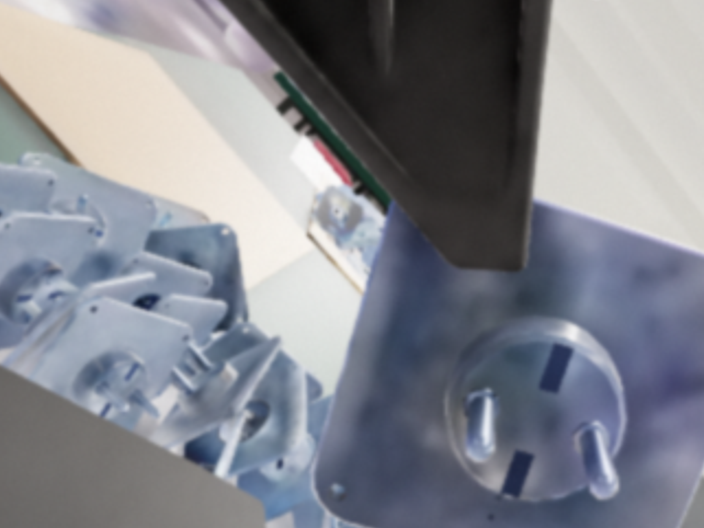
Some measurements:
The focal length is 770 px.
Q: Need the closer of the tan cardboard sheet at (119, 143) and the blue-grey square plates at (334, 211) to the camera.
A: the tan cardboard sheet
Q: Estimate how far from the lens the point at (514, 452) is. Measure in centimetres.
A: roughly 12.1 centimetres
Q: Find which of the point at (268, 285) and the point at (676, 253) lies farther from the camera.
A: the point at (268, 285)
Q: Which is nearer to the camera, would you say: the point at (362, 312) or the point at (66, 366)?
A: the point at (362, 312)
Q: Is the point at (275, 231) more remote from the camera than the blue-grey square plate at (540, 474)? Answer yes or no.
A: yes
Q: Let me know the depth of the point at (33, 193). Measure in centimetres.
A: roughly 36.3 centimetres
Q: Can you estimate how far the point at (268, 285) is from the blue-grey square plates at (334, 211) in centimetres?
A: roughly 39.1 centimetres
Q: how far away is the tan cardboard sheet at (119, 143) from the blue-grey square plate at (540, 474)
Measure in centimetres.
A: roughly 60.7 centimetres
